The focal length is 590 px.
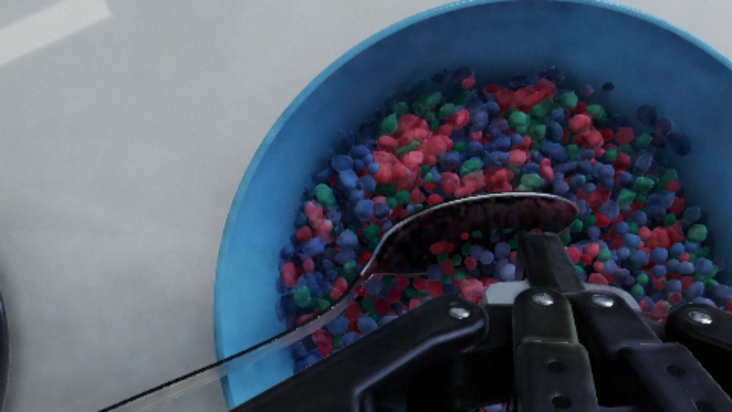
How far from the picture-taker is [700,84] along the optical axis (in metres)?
0.165

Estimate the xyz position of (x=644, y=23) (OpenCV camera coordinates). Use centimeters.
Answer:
(7.7, -5.0, 16.0)

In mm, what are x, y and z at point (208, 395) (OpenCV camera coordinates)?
(-58, 73, 227)

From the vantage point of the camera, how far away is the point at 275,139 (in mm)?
166

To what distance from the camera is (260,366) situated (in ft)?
0.576

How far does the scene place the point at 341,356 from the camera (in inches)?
4.06

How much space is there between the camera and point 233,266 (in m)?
0.169

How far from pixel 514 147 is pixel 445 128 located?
0.077ft

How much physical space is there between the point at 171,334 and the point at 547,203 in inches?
5.83

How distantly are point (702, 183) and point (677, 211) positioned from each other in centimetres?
1.3

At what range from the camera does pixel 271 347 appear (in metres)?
0.159

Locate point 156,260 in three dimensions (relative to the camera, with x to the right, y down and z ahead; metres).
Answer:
(-0.077, 0.022, 0.233)

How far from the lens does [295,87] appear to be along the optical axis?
23.3 centimetres

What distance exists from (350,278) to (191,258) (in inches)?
2.84

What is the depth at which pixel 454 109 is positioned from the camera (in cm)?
18.6

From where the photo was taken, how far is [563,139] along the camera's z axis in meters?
0.190

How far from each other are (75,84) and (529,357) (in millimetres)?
211
